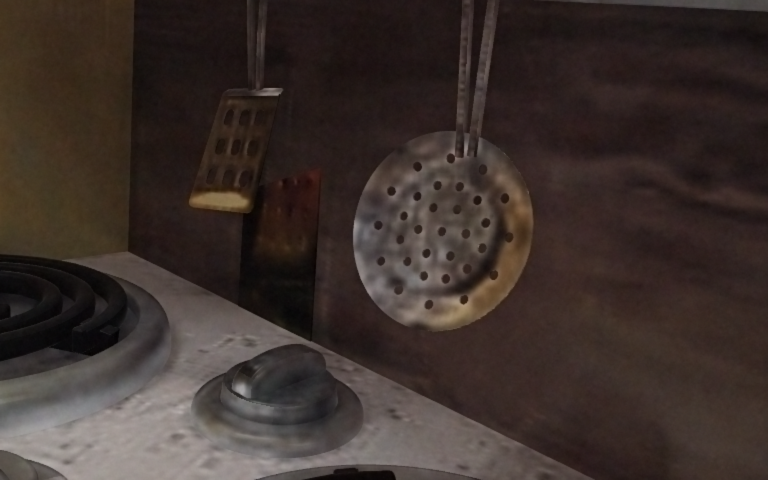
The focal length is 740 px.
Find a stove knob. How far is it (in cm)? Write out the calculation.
Pixel: (300, 372)
Edge pixels: (222, 384), (337, 384)
Span in the image = 337 - 222 = 115 px
Real span ≈ 3.6 cm
Distance from the camera = focal length × real span / span in the image = 740 × 3.6 / 115 = 23.2 cm
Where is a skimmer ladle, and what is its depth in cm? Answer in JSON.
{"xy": [511, 215], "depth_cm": 16.7}
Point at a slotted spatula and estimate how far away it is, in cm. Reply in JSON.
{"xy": [238, 164], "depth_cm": 23.7}
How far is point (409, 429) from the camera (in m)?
0.238
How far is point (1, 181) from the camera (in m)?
0.332
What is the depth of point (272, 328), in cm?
30.7
